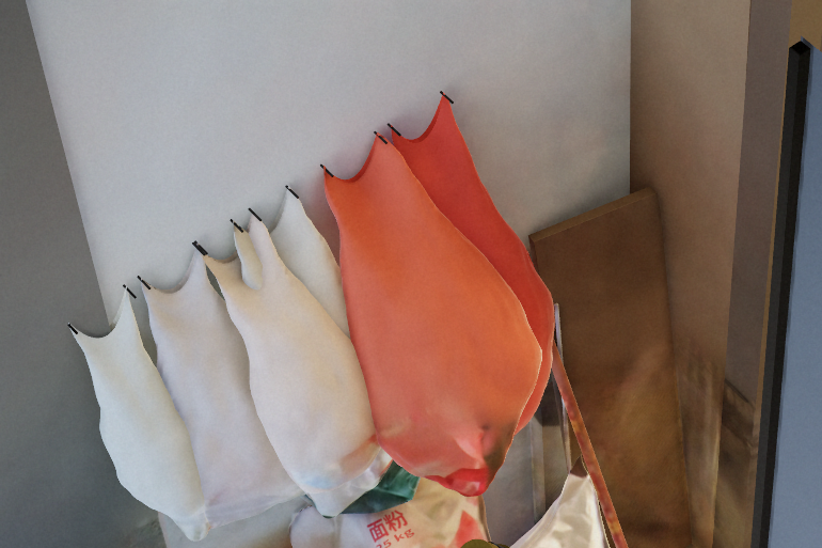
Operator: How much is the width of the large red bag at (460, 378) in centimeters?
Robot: Roughly 28cm
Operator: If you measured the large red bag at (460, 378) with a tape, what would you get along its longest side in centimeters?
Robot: Roughly 58cm
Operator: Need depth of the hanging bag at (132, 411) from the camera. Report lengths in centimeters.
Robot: Roughly 400cm
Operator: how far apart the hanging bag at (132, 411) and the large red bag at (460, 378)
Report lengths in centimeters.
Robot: Roughly 51cm
